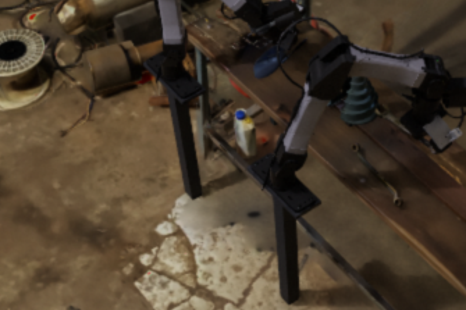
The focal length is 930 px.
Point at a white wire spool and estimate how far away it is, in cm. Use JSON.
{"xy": [18, 79], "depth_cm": 329.9}
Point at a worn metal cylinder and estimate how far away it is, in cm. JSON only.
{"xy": [95, 4], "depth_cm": 340.2}
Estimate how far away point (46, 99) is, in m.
3.393
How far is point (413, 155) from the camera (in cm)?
240.7
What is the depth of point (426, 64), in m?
2.112
